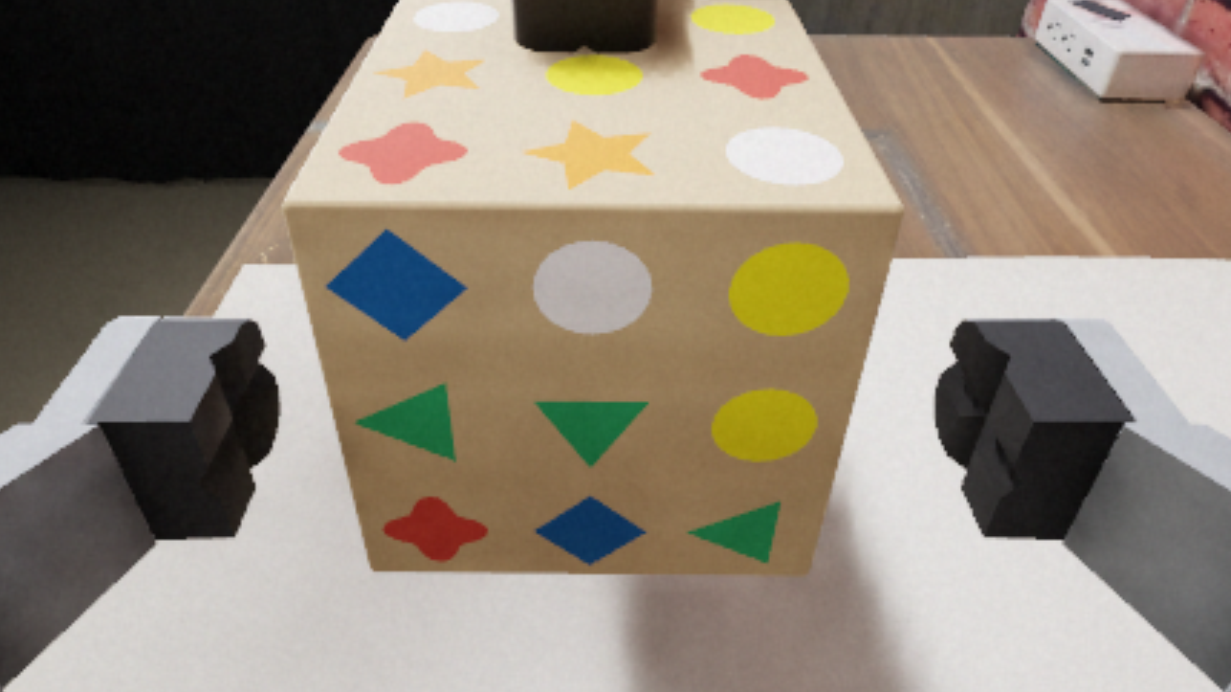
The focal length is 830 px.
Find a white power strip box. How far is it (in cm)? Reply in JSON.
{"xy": [1126, 38], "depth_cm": 70.5}
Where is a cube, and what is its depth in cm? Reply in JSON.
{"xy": [670, 357], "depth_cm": 8.1}
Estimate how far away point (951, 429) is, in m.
0.094
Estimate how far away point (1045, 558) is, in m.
0.333
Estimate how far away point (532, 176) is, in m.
0.075
